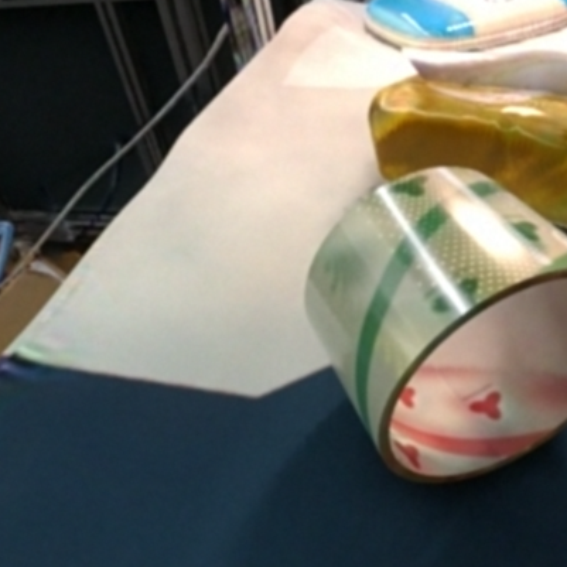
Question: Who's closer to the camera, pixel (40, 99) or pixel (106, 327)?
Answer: pixel (106, 327)

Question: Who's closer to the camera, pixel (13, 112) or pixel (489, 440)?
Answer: pixel (489, 440)

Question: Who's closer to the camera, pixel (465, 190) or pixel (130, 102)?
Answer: pixel (465, 190)

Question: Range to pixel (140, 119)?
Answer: about 4 feet

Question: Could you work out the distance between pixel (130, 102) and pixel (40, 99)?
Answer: about 1 foot

